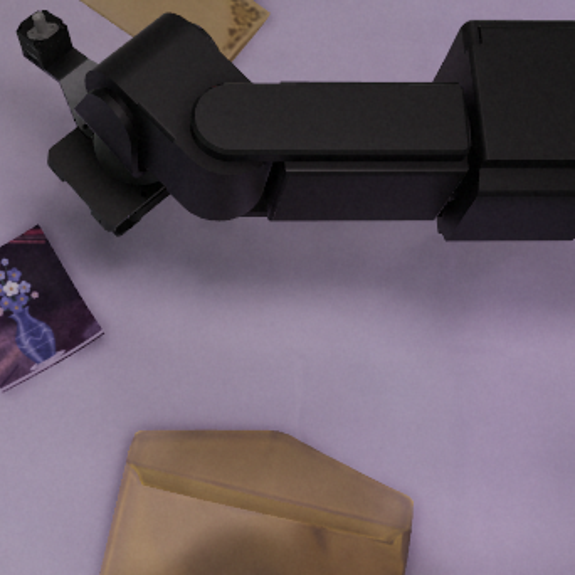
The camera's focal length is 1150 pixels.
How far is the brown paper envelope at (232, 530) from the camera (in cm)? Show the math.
Physical size ≈ 21.6 cm
Endpoints: (116, 504), (405, 570)
Size in pixels = √((405 - 116)² + (570 - 504)²) = 296 px
Distance from the camera = focal length × physical size / size in pixels = 1150 × 21.6 / 296 = 83.9 cm
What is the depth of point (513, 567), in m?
0.852
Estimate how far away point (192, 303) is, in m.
0.877
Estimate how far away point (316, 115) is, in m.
0.613
